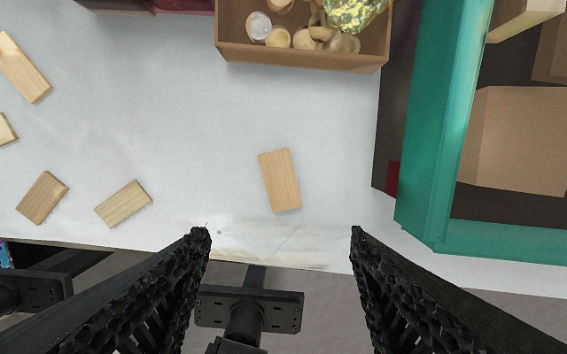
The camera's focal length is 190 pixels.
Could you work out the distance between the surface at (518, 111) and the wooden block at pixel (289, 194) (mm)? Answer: 240 mm
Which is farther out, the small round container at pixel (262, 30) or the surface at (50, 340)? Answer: the small round container at pixel (262, 30)
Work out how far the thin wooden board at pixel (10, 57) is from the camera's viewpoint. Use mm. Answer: 291 mm
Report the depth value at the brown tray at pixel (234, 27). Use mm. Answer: 280 mm
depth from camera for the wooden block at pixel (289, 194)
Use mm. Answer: 297 mm
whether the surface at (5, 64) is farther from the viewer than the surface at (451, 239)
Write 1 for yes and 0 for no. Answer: 1
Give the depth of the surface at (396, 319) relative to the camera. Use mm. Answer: 67 mm
